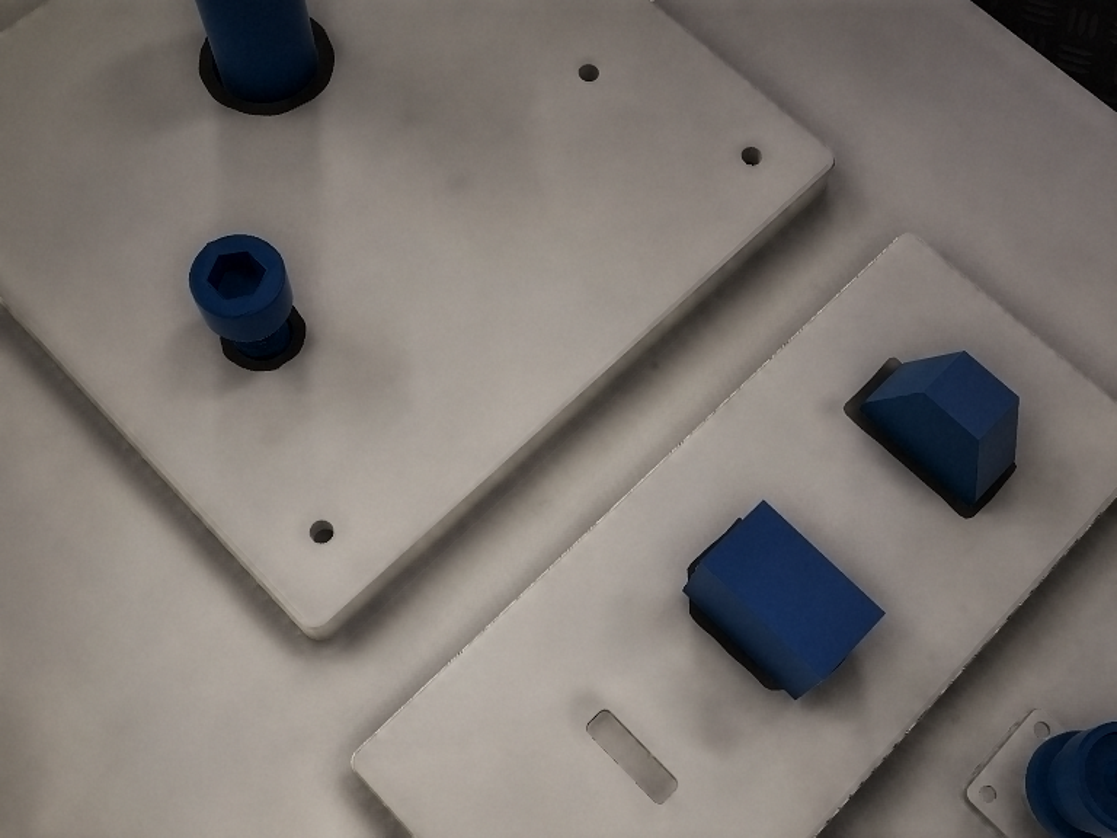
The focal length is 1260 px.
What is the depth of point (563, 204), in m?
0.198
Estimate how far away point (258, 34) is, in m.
0.188
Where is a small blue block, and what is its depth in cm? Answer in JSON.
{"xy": [940, 419], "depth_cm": 17.2}
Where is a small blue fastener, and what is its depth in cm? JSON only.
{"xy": [239, 277], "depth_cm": 17.6}
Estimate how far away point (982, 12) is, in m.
0.227
